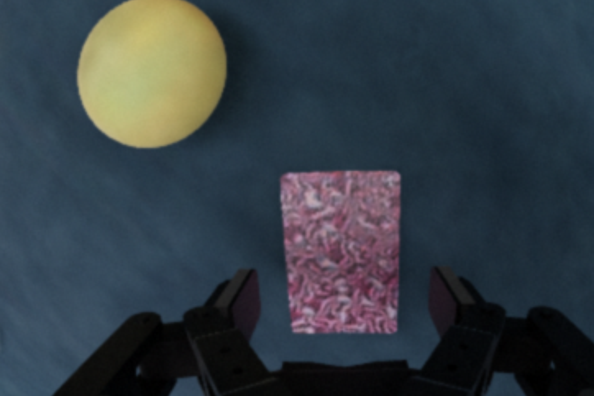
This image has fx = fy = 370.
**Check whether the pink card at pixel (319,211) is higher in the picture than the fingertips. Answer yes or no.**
Yes.

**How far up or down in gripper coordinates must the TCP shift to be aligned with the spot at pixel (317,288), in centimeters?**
Move the gripper 1.4 cm down.

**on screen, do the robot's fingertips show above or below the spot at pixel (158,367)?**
In the frame, the robot's fingertips are above the spot at pixel (158,367).

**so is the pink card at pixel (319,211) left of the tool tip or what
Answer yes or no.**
yes

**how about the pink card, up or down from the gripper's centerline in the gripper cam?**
Up, as the camera sees it.

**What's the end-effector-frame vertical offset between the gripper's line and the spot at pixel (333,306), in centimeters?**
Should be 2.4 cm down.

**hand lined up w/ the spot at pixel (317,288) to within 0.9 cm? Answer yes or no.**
no

